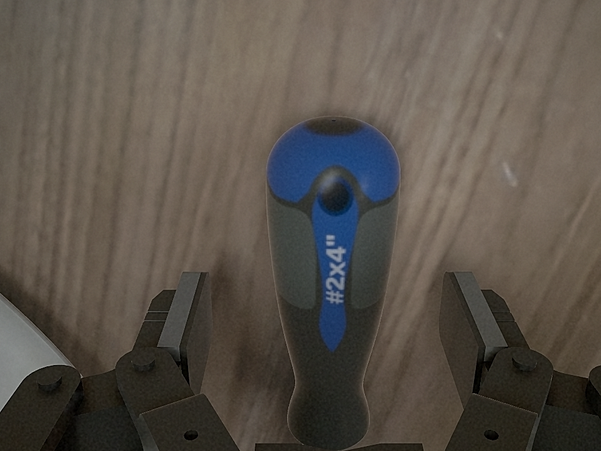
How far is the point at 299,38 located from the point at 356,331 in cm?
8.6

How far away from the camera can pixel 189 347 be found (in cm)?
15.2

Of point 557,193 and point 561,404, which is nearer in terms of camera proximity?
point 561,404

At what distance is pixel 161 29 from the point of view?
0.187m

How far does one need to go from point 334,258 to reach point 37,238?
10.2cm

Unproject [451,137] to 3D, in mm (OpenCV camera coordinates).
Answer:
(46, -26, 200)

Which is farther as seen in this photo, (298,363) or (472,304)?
(298,363)

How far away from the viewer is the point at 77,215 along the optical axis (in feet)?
0.696

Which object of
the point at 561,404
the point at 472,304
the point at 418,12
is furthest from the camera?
the point at 418,12

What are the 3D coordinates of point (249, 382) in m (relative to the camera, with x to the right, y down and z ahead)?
(-0.019, 0.057, 0.241)

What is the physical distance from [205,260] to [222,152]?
0.126 ft

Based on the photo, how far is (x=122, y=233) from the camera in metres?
0.215

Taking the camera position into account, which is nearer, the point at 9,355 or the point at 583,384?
the point at 583,384

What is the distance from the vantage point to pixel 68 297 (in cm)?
22.6

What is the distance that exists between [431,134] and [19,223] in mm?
133

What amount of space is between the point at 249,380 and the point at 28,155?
108mm

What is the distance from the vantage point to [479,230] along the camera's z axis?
21.4 centimetres

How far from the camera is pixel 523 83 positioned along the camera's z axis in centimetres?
19.3

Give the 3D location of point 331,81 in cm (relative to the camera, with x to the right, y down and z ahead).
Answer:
(0.9, -4.2, 19.3)

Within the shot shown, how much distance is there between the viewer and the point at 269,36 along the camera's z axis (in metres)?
0.188

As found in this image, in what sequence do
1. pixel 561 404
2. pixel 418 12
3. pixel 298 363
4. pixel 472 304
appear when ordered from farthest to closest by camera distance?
pixel 298 363 > pixel 418 12 > pixel 472 304 > pixel 561 404

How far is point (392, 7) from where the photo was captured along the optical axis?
0.603 feet

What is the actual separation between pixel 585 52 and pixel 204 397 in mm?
144
